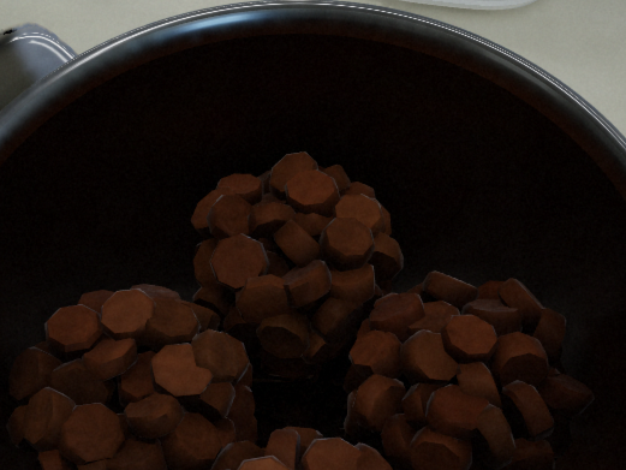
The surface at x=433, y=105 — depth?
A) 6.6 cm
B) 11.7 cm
B
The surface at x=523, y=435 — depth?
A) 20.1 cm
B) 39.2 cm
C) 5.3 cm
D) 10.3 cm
D
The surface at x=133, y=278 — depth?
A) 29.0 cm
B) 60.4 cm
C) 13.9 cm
C
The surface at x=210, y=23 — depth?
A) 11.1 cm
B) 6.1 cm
A
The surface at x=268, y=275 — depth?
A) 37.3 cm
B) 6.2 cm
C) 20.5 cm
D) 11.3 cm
D
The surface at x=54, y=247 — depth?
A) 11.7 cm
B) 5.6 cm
A
